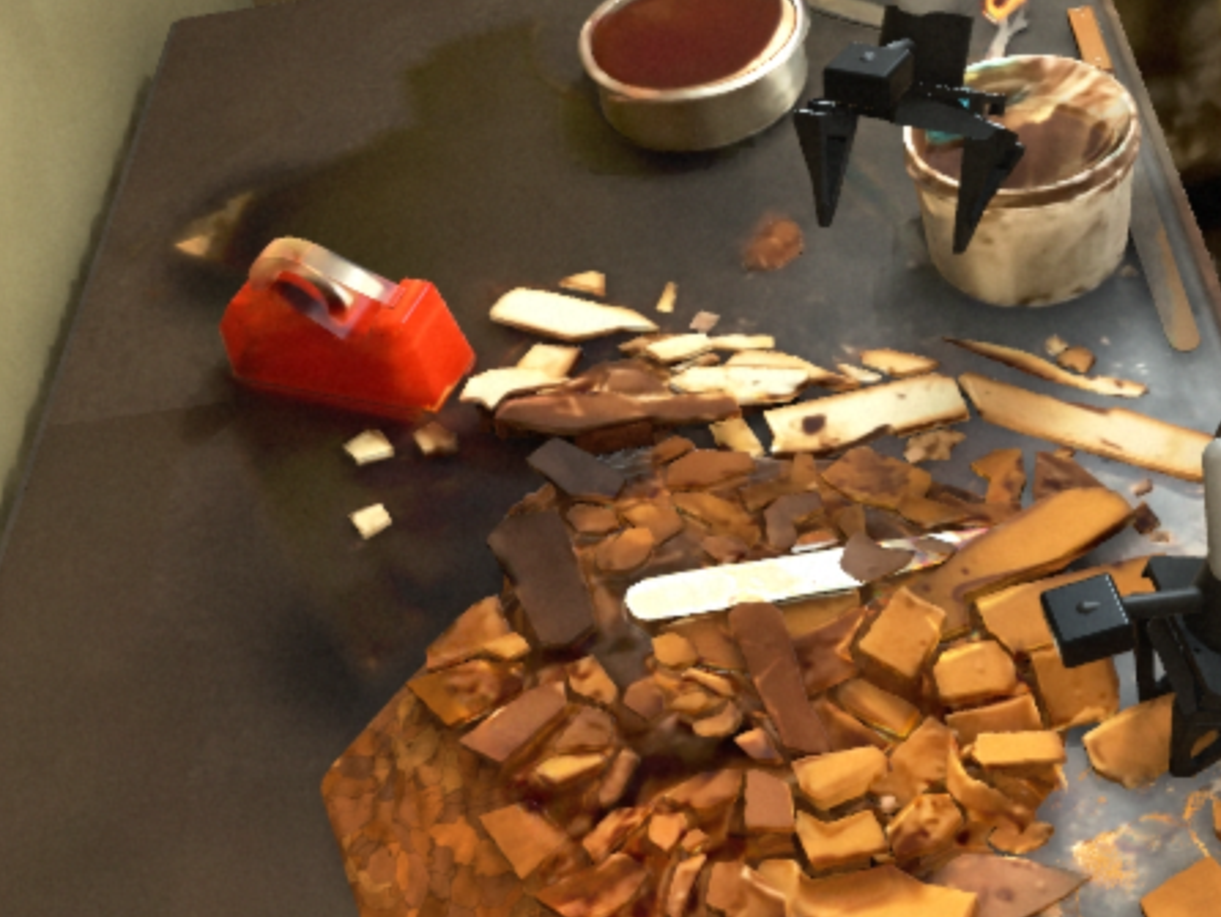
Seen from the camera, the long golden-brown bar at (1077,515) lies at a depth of 120 centimeters.
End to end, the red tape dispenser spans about 19 centimeters.
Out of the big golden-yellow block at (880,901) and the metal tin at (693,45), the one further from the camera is the metal tin.
